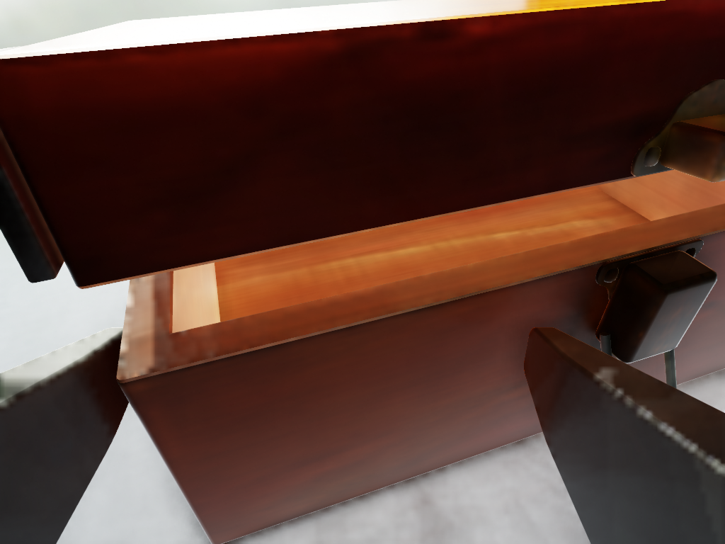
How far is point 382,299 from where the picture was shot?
84 mm

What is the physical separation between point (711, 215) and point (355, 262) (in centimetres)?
12.2

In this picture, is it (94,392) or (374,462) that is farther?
(374,462)

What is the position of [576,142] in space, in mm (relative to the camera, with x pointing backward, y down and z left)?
(-75, -22, -36)

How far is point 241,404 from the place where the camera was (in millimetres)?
83

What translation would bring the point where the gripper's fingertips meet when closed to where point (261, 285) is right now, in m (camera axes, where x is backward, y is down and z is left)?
(-0.091, -0.010, 0.035)

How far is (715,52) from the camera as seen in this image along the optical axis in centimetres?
7.5

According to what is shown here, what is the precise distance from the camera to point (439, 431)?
0.370 feet

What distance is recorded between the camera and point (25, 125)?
5.0cm

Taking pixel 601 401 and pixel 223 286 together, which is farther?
pixel 223 286

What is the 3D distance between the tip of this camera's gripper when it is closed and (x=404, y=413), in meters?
0.03

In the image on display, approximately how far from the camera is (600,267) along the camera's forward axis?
0.09 metres

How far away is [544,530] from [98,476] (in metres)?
0.12

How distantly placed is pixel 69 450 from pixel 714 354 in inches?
6.79

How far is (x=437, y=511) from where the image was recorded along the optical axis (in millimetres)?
118

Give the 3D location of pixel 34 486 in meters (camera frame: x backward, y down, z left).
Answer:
(-0.063, 0.030, 0.046)

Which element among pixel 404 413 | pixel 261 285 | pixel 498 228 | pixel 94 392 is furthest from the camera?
pixel 498 228

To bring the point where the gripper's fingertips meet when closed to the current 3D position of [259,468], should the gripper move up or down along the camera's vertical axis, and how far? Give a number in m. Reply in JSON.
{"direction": "down", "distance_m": 0.027}

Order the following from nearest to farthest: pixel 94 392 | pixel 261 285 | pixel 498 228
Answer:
pixel 94 392 → pixel 261 285 → pixel 498 228

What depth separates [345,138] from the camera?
6.2 cm

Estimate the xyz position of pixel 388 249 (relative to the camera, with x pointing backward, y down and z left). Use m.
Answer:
(-0.198, -0.010, -0.012)

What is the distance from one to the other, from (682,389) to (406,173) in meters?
0.14

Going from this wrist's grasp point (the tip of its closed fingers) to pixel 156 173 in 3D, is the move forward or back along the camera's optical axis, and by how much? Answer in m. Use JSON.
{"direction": "back", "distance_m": 0.033}

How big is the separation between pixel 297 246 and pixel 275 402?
0.399 feet

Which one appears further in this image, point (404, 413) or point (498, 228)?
point (498, 228)

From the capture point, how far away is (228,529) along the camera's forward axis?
108 mm

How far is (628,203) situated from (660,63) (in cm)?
17.1
